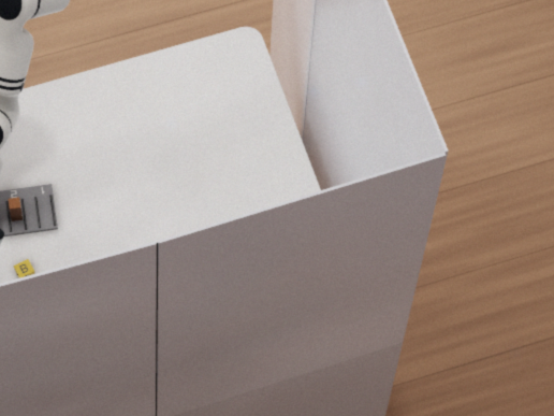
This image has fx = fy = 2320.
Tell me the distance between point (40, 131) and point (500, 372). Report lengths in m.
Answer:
1.12 meters.
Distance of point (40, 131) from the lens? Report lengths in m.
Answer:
3.74 meters.
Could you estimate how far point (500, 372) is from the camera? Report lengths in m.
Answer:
4.38 meters.
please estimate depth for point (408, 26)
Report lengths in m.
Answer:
4.69 meters.
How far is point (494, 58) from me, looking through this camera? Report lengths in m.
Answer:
4.66 meters.
